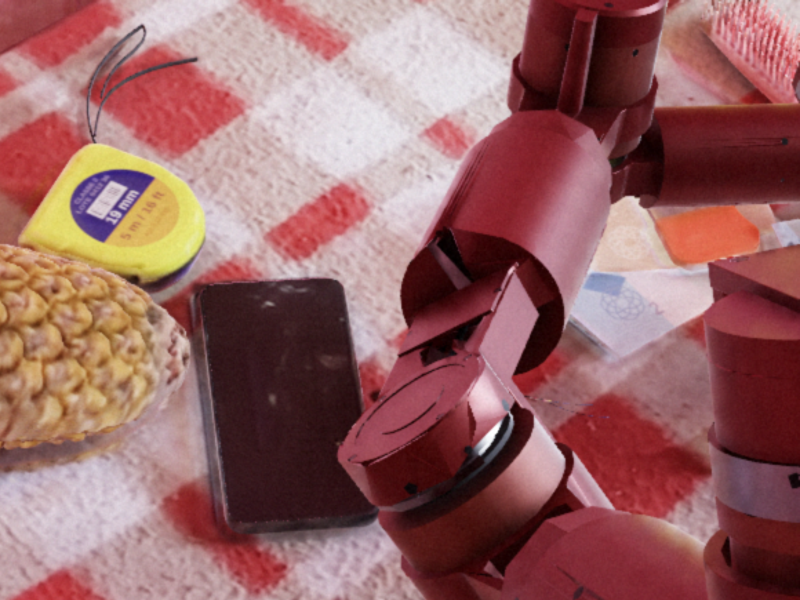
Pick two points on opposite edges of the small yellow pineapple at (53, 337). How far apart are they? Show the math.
Actual span ≈ 9.0 cm
Edges: (53, 255), (53, 442)
Span in pixels = 442 − 255 = 187 px
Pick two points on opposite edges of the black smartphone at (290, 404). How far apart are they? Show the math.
Actual span ≈ 7.5 cm
Edges: (212, 414), (362, 396)
Span in pixels = √((362 − 212)² + (414 − 396)²) = 151 px
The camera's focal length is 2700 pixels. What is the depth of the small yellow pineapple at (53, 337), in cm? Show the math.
Depth = focal length × actual span ÷ span in pixels = 2700 × 9.0 ÷ 187 = 129.9 cm
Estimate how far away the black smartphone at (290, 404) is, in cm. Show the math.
Depth = focal length × actual span ÷ span in pixels = 2700 × 7.5 ÷ 151 = 134.1 cm
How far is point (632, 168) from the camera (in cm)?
122.2
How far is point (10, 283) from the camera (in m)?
1.261
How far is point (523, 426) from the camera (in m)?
0.986
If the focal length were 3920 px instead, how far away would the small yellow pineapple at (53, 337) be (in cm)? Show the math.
Depth = focal length × actual span ÷ span in pixels = 3920 × 9.0 ÷ 187 = 188.7 cm
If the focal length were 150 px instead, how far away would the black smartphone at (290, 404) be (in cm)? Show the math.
Depth = focal length × actual span ÷ span in pixels = 150 × 7.5 ÷ 151 = 7.5 cm
